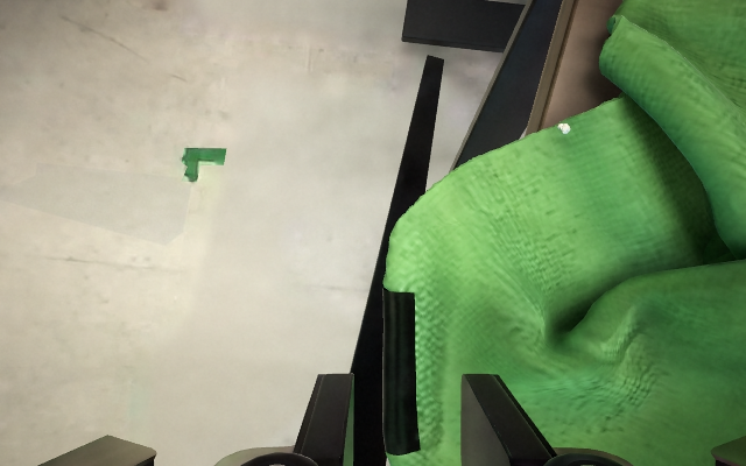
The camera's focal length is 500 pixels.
Operator: Relative to the gripper's current aim, how far over and up or down is point column 513, row 259? Use a full sentence.
Robot: Getting the TCP in line with point column 513, row 259 takes 1.3 in to the right and 1.1 in up.
Operator: Distance, please: fingertips to point column 436, row 396. Use a full sentence.
Robot: Point column 436, row 396 is located 1.8 in from the end effector's fingertips.
Operator: Give me the fingertip distance to point column 556, row 387. Use a full sentence.
Robot: From the end effector fingertips to point column 556, row 387 it is 2.2 in.
